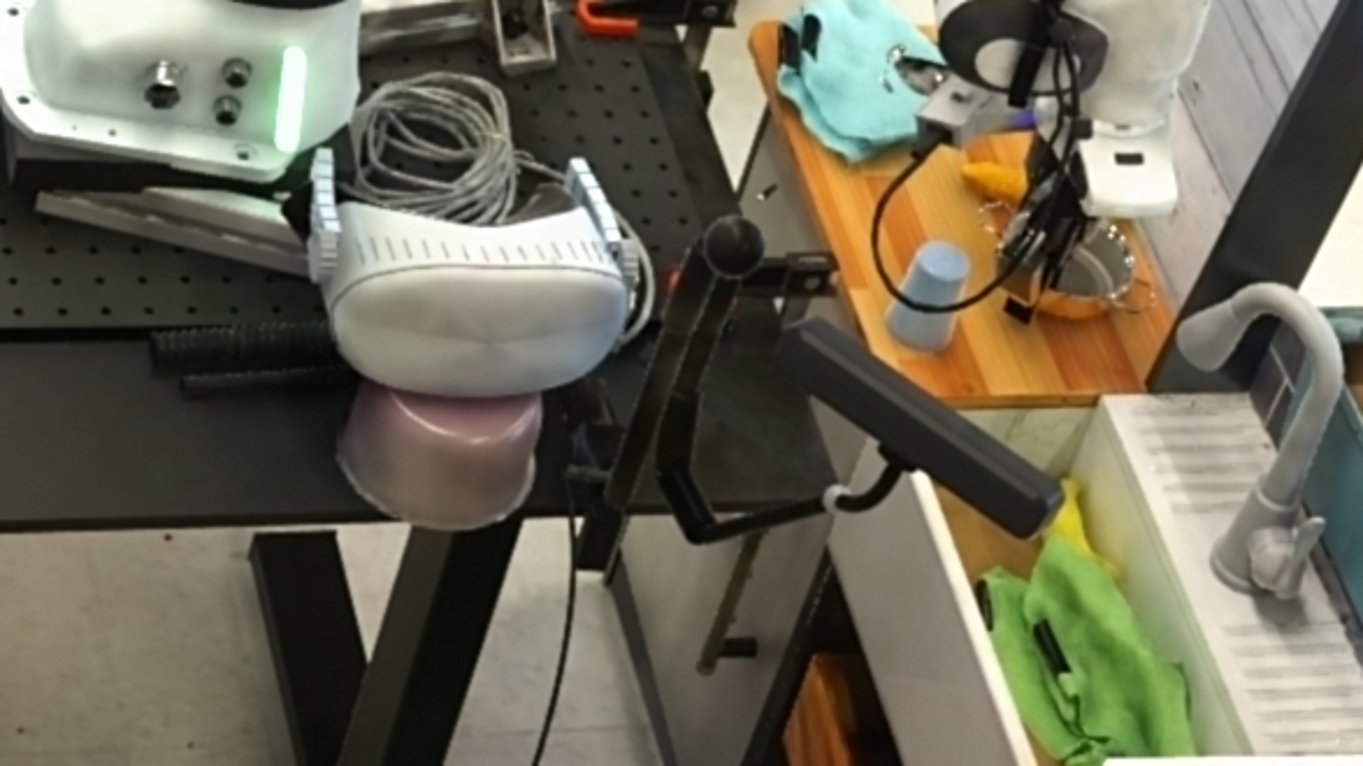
Is the breadth of the pink bowl smaller than 0.05 m? Yes or no?
No.

What is the maximum extent of the pink bowl?
0.12 m.

Which one is more distant from the lens: the blue cloth at 844,38 or the pink bowl?
The blue cloth.

